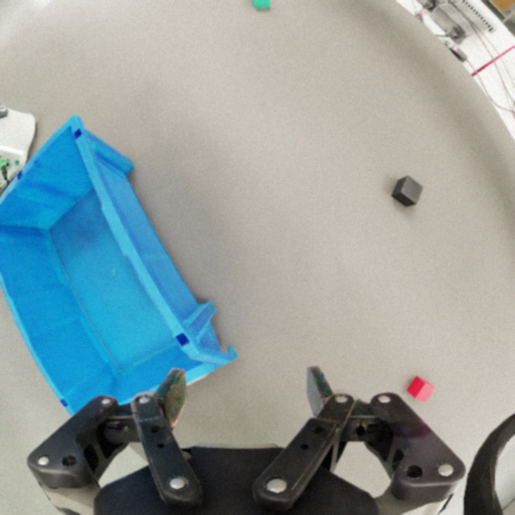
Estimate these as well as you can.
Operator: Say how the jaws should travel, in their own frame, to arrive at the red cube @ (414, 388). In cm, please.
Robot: right by 30.2; down by 17.4; forward by 22.6
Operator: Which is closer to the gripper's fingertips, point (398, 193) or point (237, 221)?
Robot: point (237, 221)
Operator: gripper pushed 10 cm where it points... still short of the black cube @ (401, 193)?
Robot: yes
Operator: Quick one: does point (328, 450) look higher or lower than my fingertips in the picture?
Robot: lower
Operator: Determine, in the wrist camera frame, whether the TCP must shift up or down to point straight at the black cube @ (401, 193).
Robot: up
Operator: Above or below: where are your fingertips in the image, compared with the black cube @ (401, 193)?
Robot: below
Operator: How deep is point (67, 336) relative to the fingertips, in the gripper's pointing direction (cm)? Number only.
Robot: 17.0
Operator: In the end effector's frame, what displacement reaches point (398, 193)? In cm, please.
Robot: right by 23.1; up by 17.6; forward by 21.3
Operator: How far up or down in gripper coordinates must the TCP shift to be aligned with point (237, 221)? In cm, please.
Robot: up by 12.8
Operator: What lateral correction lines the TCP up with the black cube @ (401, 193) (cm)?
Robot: right by 23.3
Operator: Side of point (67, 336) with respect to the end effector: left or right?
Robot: left
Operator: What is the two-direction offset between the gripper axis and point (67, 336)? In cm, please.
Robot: left by 30.3; down by 5.3
